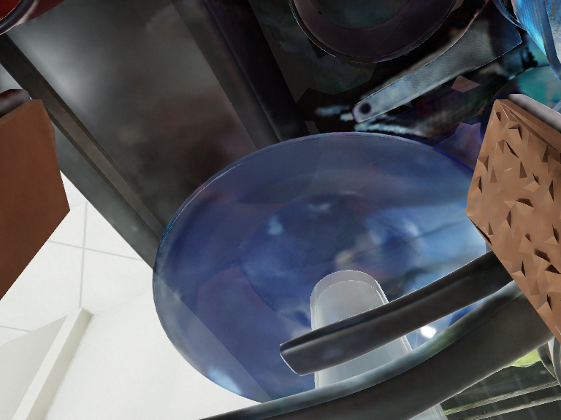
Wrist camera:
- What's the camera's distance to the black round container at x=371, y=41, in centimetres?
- ~32.1 cm
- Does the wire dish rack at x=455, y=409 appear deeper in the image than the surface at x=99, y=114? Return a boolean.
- true
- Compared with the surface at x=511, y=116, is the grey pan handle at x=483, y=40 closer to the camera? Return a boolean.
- false
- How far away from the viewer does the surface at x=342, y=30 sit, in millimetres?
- ~333 mm
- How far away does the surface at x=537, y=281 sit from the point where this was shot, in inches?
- ~2.8 in
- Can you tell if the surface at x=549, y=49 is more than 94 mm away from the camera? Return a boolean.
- true
